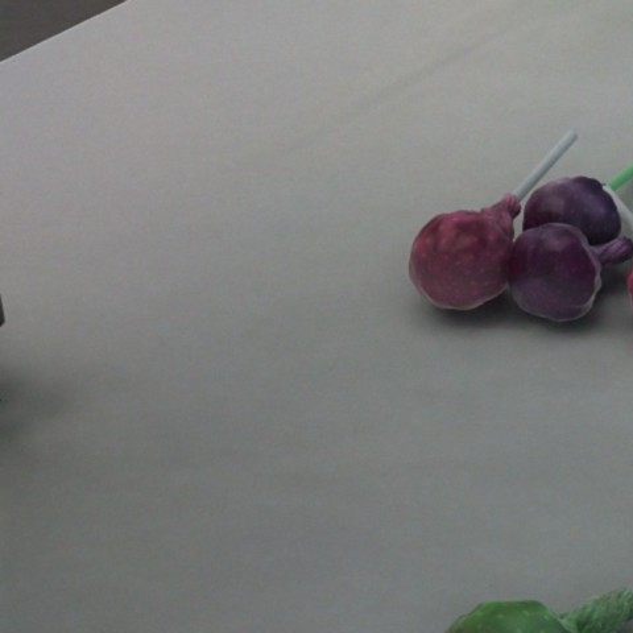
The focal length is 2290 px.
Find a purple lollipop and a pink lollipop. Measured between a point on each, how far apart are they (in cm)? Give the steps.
Purple lollipop: at (537, 271), depth: about 56.9 cm
Pink lollipop: at (460, 265), depth: about 57.5 cm
Gap in the image plane: about 1.9 cm
Depth gap = 57.5 - 56.9 = 0.6 cm
Straight-line distance = sqrt(gap in the image plane^2 + depth gap^2) = sqrt(1.9^2 + 0.6^2) = 2.0 cm
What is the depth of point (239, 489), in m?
0.523
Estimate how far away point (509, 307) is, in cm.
59.1
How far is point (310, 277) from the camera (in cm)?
61.8
